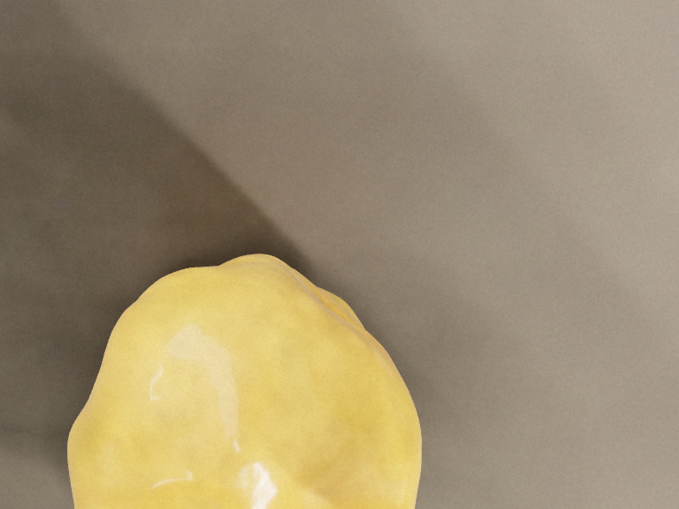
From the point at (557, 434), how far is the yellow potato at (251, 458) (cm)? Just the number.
10.2
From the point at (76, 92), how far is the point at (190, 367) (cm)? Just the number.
5.4
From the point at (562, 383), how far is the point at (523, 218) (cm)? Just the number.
4.4
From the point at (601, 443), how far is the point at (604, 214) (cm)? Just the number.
6.1
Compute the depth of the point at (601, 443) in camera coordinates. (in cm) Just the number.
24.1
